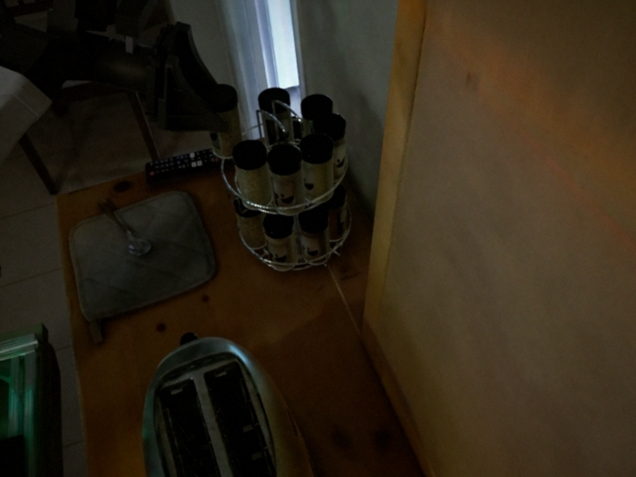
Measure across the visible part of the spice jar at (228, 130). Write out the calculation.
Actual size ≈ 4.2 cm
Edges: (209, 134), (241, 129)
Apparent size = √((241 − 209)² + (134 − 129)²) = 32 px
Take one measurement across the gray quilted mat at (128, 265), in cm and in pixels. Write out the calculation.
Actual size ≈ 21.3 cm
Edges: (77, 287), (205, 232)
Apparent size = √((205 − 77)² + (287 − 232)²) = 139 px
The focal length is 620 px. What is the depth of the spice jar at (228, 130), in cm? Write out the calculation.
Depth = focal length × actual size / apparent size = 620 × 4.2 / 32 = 81.4 cm
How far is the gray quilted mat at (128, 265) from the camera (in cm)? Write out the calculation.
Depth = focal length × actual size / apparent size = 620 × 21.3 / 139 = 95.0 cm
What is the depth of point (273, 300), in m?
0.935
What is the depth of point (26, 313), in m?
2.013
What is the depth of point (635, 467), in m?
0.357
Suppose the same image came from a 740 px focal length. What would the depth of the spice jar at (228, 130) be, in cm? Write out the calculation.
Depth = focal length × actual size / apparent size = 740 × 4.2 / 32 = 97.1 cm
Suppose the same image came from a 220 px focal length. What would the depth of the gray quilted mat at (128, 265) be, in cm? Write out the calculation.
Depth = focal length × actual size / apparent size = 220 × 21.3 / 139 = 33.7 cm
